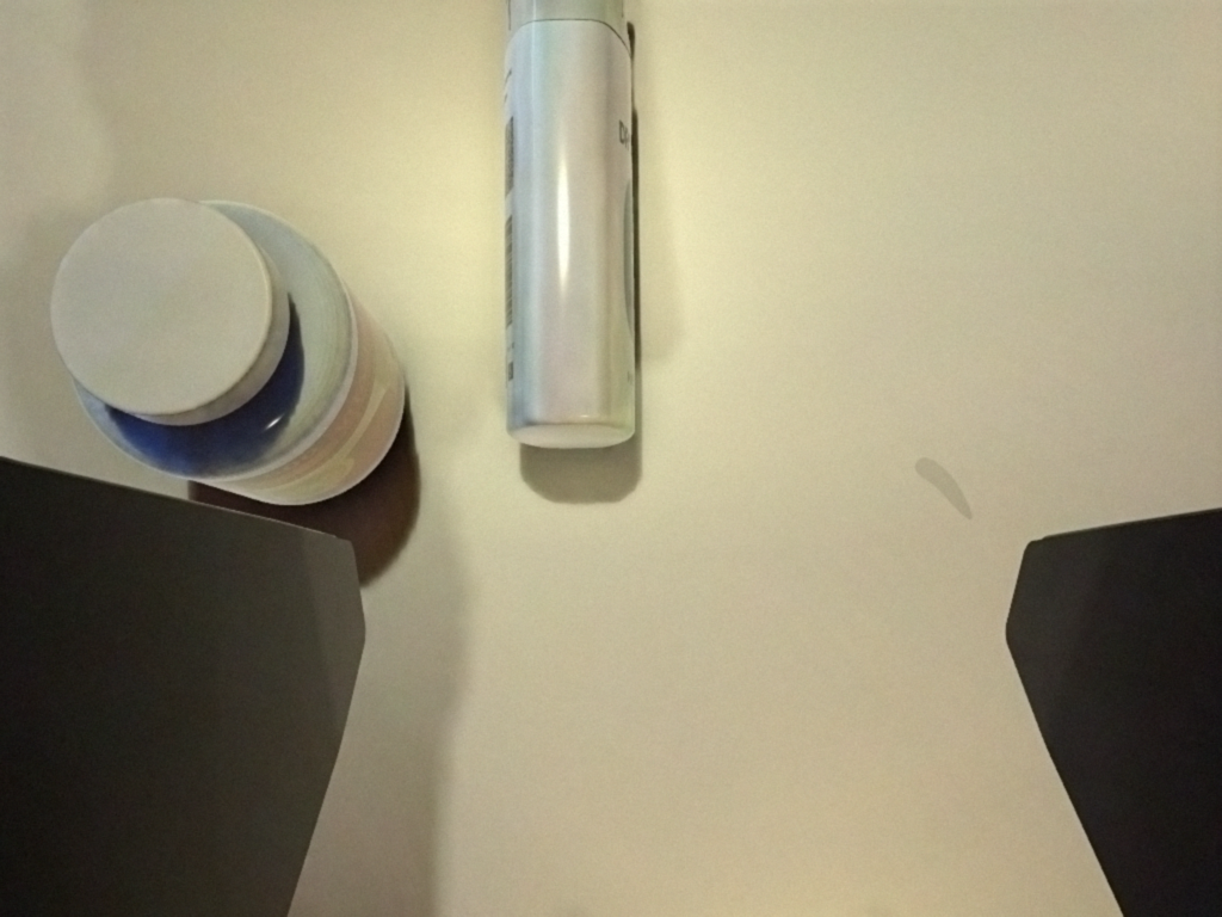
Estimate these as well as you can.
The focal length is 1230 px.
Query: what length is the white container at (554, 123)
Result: It's about 3.8 in long.
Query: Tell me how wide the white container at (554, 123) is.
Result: roughly 1.2 in
